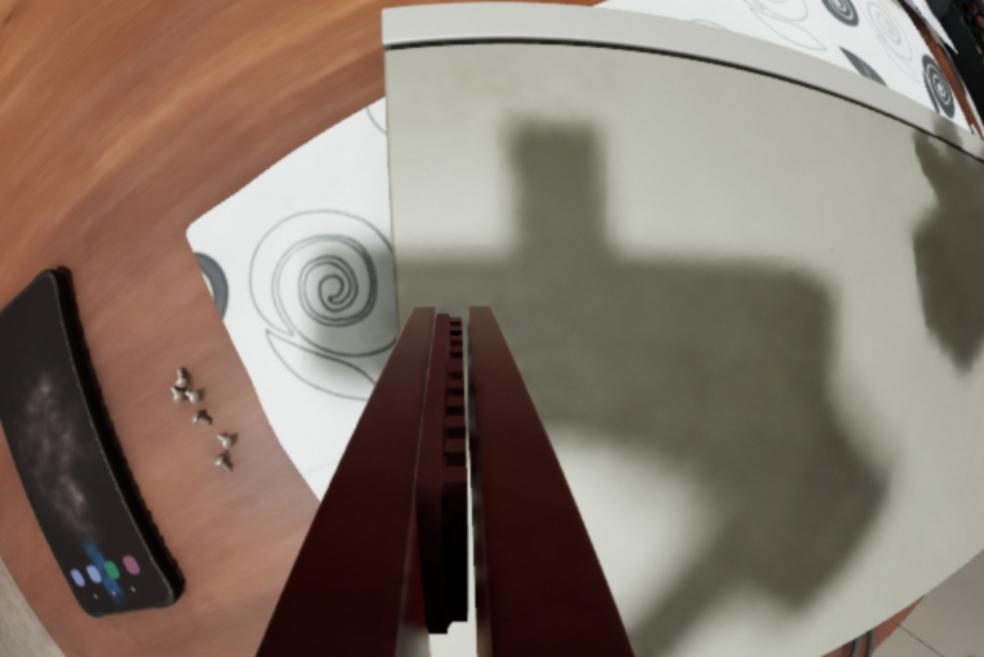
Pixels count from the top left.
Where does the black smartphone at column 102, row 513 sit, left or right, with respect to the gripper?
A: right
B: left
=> B
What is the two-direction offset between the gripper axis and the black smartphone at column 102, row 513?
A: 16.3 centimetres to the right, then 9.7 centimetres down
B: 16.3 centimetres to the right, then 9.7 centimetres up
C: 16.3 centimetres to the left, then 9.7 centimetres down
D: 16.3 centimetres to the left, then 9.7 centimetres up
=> C
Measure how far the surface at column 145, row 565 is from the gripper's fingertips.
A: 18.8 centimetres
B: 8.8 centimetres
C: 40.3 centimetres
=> A
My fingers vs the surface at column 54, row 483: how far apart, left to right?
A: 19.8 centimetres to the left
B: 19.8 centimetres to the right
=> A
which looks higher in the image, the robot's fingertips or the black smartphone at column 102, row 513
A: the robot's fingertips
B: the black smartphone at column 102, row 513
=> A
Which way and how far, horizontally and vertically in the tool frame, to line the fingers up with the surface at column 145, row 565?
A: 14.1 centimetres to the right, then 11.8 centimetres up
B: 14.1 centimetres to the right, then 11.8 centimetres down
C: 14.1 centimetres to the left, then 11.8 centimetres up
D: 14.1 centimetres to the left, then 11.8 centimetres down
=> D
